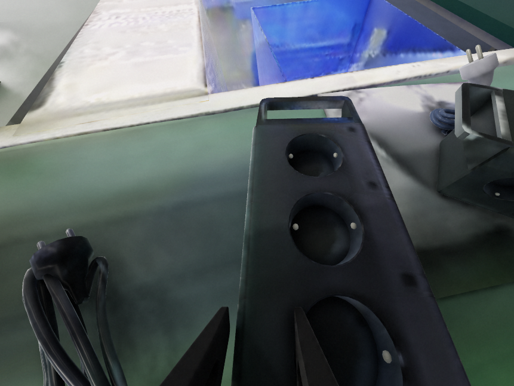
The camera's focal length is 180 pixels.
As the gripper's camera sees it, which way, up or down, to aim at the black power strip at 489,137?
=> up
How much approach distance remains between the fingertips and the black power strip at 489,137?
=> approximately 98 millimetres
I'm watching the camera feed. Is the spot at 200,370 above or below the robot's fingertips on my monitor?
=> below
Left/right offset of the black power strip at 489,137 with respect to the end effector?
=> right: 195 millimetres
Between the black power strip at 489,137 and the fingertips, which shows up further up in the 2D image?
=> the black power strip at 489,137
